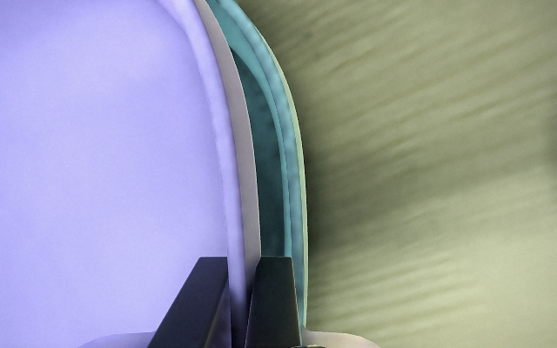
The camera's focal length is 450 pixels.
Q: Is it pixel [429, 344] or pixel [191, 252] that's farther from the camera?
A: Pixel [429, 344]
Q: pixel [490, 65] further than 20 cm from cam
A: No
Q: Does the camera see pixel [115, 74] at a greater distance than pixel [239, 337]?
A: Yes
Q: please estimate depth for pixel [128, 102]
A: 10.9 cm
